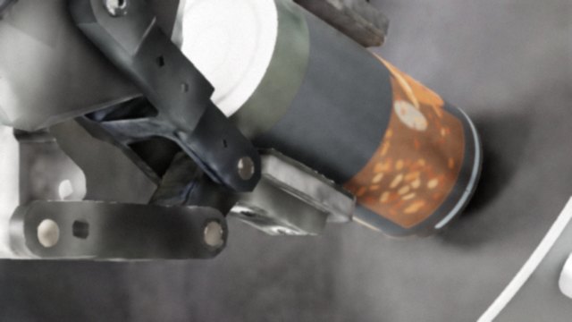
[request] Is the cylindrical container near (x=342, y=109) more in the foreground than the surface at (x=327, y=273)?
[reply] Yes
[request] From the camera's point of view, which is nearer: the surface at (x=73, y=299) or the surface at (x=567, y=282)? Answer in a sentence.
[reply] The surface at (x=567, y=282) is nearer.
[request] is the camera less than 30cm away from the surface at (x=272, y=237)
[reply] No
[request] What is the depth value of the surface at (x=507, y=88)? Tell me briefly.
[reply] Approximately 44.5cm.
